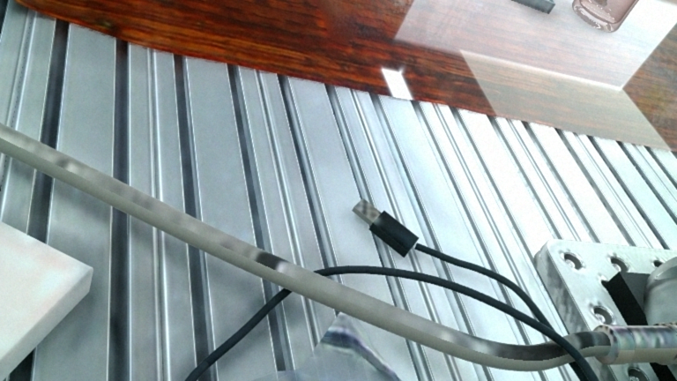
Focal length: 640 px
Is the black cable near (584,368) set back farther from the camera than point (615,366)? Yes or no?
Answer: No.
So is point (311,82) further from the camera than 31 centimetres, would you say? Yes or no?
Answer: Yes.
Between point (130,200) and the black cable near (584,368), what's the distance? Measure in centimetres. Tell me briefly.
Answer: About 24.4 centimetres, straight-line.
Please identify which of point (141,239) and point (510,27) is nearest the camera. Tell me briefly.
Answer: Point (141,239), by the look of it.
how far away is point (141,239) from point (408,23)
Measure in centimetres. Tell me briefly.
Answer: Somewhere around 40.7 centimetres.
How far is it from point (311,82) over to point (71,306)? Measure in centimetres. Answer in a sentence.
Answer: That's roughly 27.6 centimetres.
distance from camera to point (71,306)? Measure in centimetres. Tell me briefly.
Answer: Approximately 30.0 centimetres.
